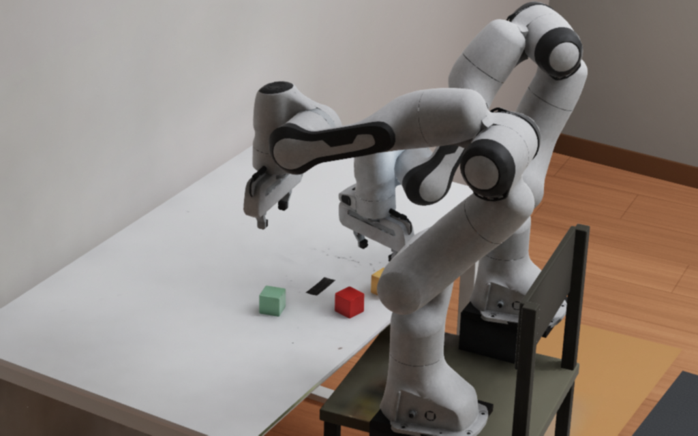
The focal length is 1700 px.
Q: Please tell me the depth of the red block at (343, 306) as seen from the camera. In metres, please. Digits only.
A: 3.74
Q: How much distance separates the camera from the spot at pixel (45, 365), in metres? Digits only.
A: 3.54
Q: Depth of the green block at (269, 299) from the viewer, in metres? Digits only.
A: 3.73
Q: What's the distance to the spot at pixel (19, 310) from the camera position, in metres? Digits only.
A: 3.74
